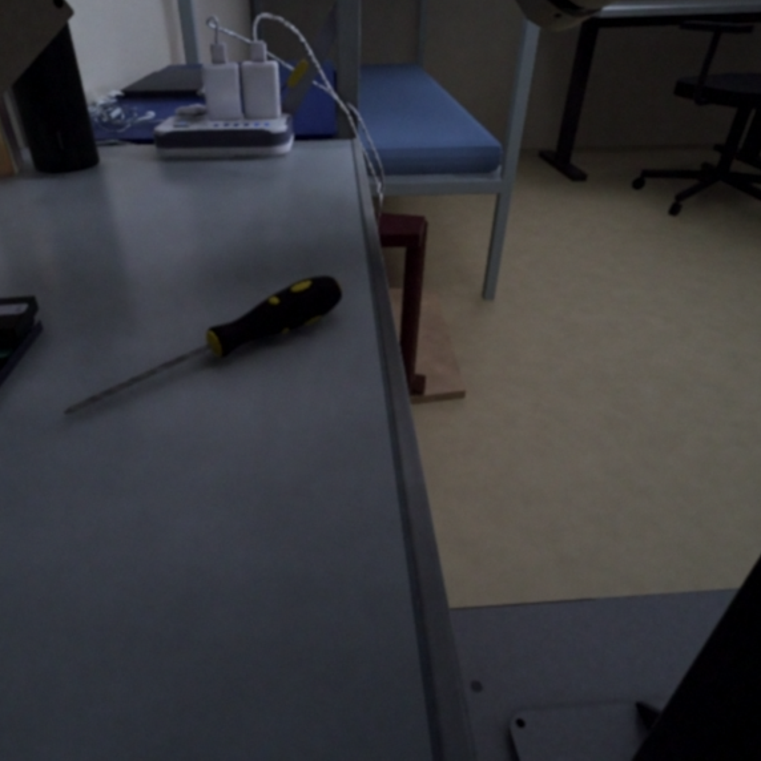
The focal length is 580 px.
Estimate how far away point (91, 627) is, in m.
0.177
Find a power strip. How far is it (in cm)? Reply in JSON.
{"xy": [205, 137], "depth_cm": 61.9}
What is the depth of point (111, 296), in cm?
36.2
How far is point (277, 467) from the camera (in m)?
0.232
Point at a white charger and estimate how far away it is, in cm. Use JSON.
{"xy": [261, 85], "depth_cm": 63.0}
